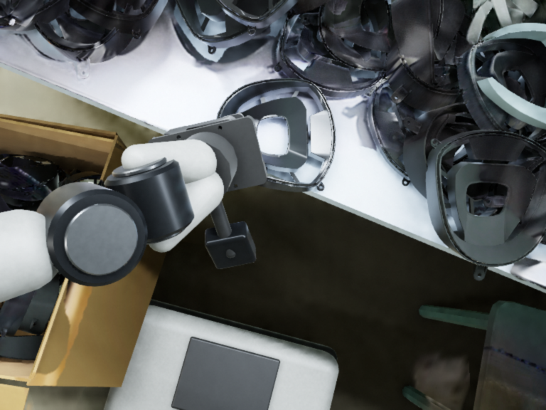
Of the pale curved insert at (503, 100) and the point at (252, 401), the lower depth value goes to the pale curved insert at (503, 100).
In terms of distance to the camera, between the point at (8, 16) and the point at (106, 404) the larger belongs to the point at (106, 404).
The point at (266, 155) is at a depth of 0.62 meters.
